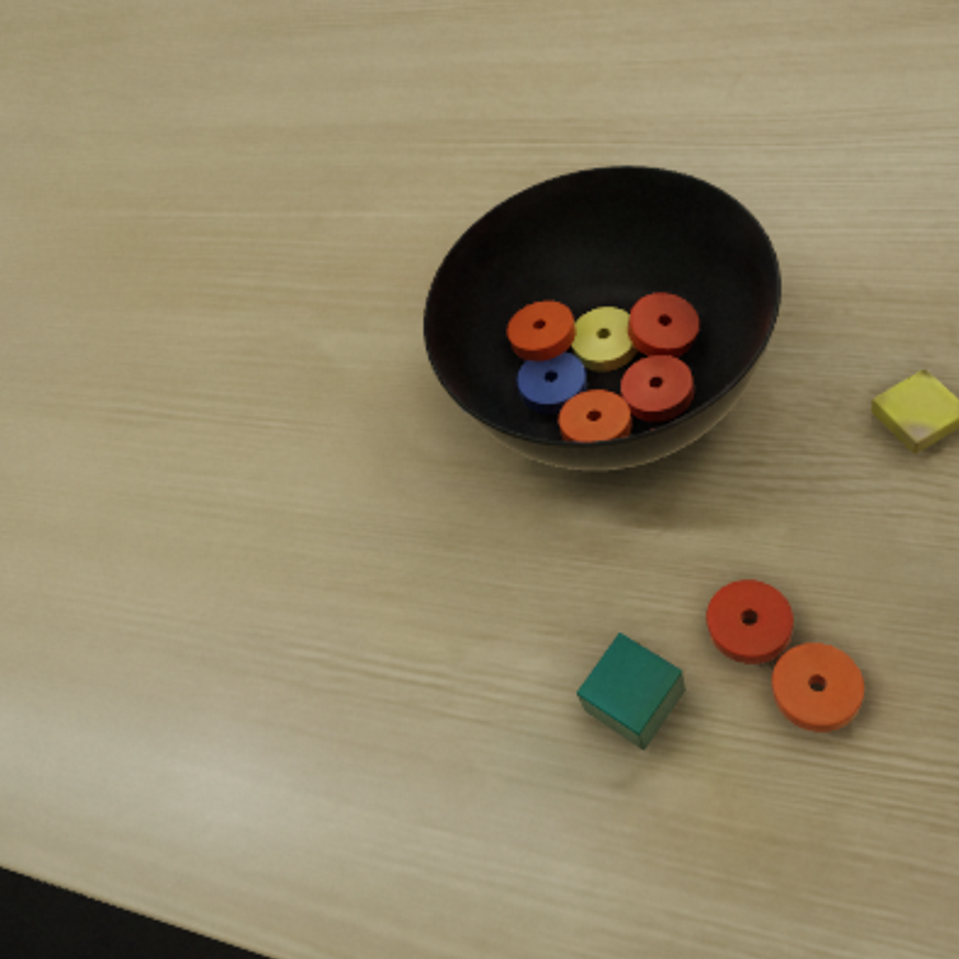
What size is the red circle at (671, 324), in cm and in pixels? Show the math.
Real span ~ 3.6 cm
Endpoints: (627, 324), (698, 324)
Span in pixels = 698 - 627 = 71 px
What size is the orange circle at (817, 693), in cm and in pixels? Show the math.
Real span ~ 3.7 cm
Endpoints: (817, 643), (817, 732)
Span in pixels = 732 - 643 = 89 px
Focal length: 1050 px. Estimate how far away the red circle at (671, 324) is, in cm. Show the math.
Depth = focal length * real span / span in pixels = 1050 * 3.6 / 71 = 53.2 cm
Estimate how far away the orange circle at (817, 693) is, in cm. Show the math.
Depth = focal length * real span / span in pixels = 1050 * 3.7 / 89 = 43.7 cm
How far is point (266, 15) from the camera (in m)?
0.831
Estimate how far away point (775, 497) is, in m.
0.499
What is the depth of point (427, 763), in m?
0.483
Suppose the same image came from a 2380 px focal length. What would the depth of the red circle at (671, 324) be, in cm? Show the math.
Depth = focal length * real span / span in pixels = 2380 * 3.6 / 71 = 120.7 cm
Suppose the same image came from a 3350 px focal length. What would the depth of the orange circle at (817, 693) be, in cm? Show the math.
Depth = focal length * real span / span in pixels = 3350 * 3.7 / 89 = 139.3 cm
